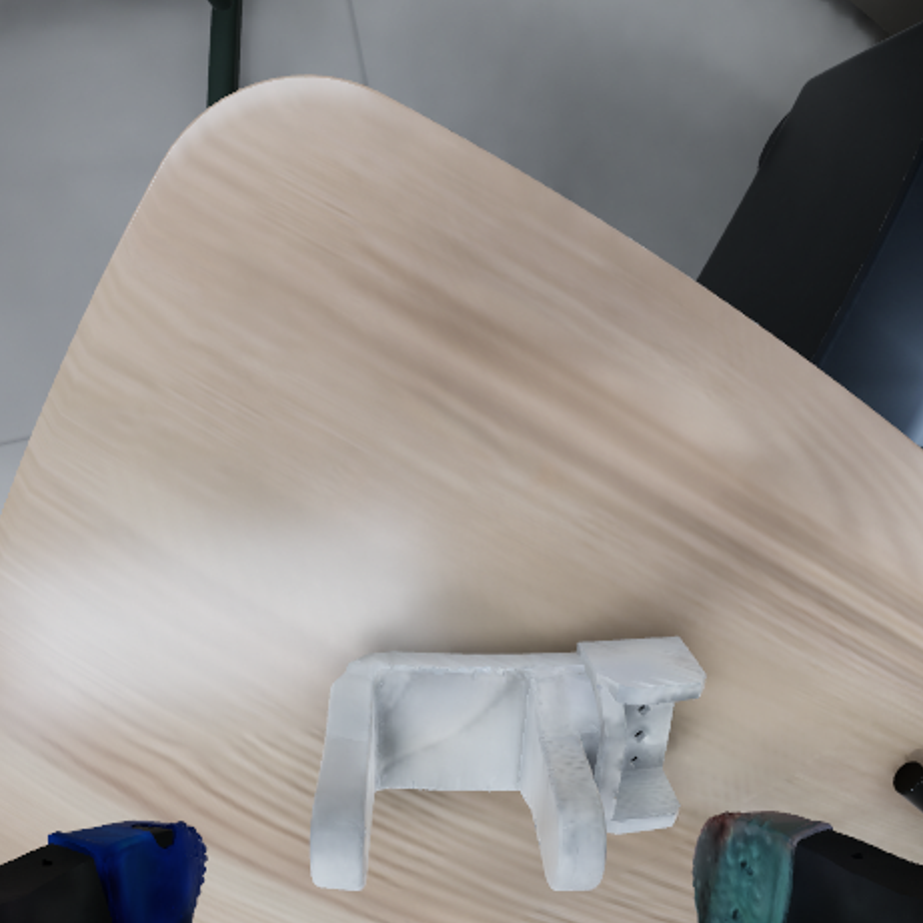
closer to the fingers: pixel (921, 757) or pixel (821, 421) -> Pixel (821, 421)
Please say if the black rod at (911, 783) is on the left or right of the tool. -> Right
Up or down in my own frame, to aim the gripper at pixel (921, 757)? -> Down
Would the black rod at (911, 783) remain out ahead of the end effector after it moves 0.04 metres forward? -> Yep
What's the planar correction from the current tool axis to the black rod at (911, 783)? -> 0.144 metres to the right; 0.029 metres down
